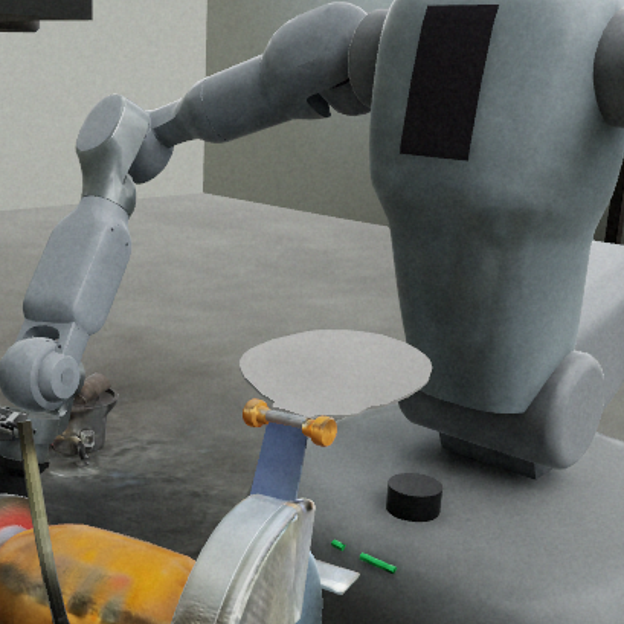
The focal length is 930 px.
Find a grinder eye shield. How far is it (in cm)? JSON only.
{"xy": [313, 371], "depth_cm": 63.3}
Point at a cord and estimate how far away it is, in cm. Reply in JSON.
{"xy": [43, 536], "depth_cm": 34.6}
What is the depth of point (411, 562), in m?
0.945
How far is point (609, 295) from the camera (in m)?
1.186
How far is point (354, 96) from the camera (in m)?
1.100
